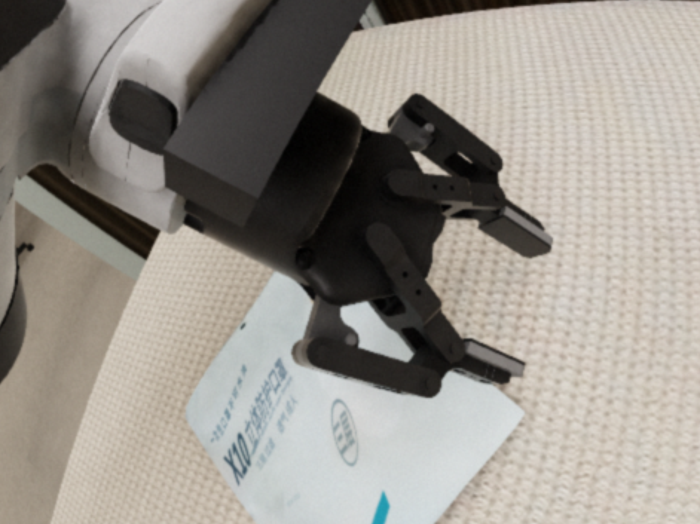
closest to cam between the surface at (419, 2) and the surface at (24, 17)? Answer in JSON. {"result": "surface at (24, 17)"}
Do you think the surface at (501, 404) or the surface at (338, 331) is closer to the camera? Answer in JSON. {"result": "surface at (338, 331)"}
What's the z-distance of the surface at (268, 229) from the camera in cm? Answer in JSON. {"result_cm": 15.9}
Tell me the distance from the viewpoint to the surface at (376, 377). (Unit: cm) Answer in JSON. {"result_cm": 17.1}
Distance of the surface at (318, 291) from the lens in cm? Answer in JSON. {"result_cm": 17.5}
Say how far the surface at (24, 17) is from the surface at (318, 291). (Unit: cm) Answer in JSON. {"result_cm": 14.1}
